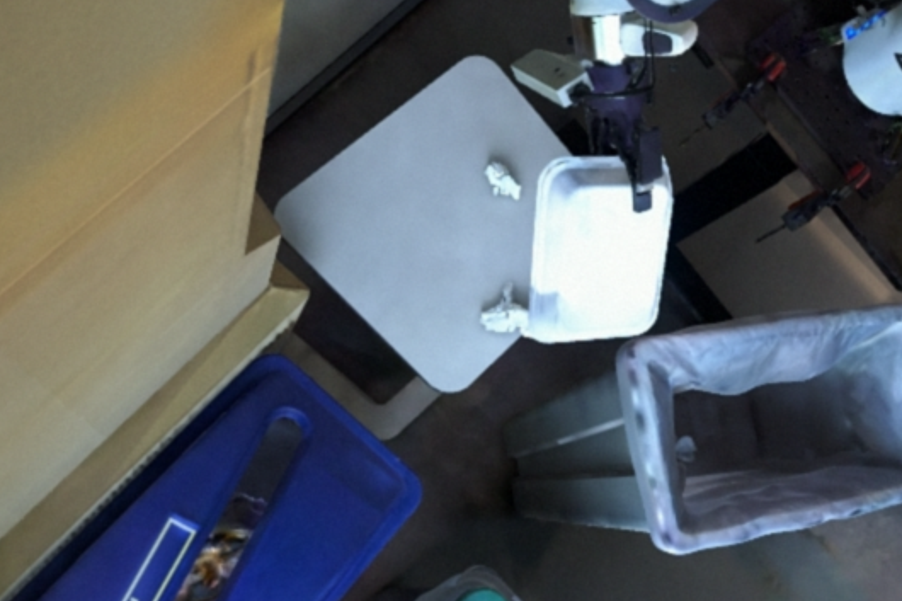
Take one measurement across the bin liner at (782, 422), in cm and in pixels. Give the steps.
Actual size ≈ 30.1 cm
Edge pixels: (760, 315), (805, 527)
Apparent size = √((805 - 760)² + (527 - 315)²) = 217 px
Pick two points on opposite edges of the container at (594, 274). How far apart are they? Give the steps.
Actual size ≈ 21.4 cm
Edge pixels: (594, 338), (607, 156)
Apparent size = √((607 - 594)² + (338 - 156)²) = 182 px
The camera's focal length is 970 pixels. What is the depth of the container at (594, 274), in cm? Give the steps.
Distance from the camera = focal length × actual size / apparent size = 970 × 21.4 / 182 = 114.1 cm
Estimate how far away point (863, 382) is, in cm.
151.3
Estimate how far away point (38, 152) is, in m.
0.348
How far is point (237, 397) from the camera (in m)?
1.221
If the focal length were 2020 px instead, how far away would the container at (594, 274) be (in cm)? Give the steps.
Distance from the camera = focal length × actual size / apparent size = 2020 × 21.4 / 182 = 237.5 cm
